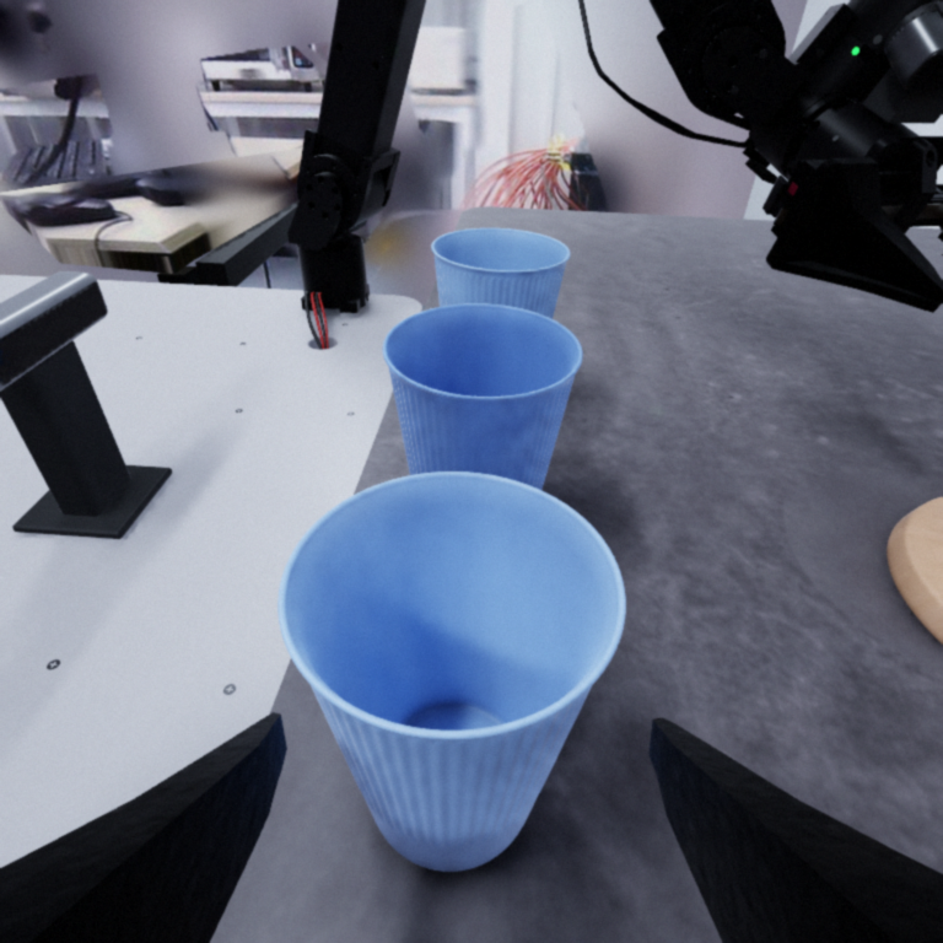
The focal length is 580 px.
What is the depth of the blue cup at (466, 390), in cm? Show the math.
True span ≈ 7.3 cm
Opposite edges: (391, 382), (567, 402)
Span in pixels = √((567 - 391)² + (402 - 382)²) = 177 px
Distance from the camera = focal length · true span / span in pixels = 580 · 7.3 / 177 = 23.9 cm
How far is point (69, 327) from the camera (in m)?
0.281
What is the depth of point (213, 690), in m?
0.246
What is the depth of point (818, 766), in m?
0.222
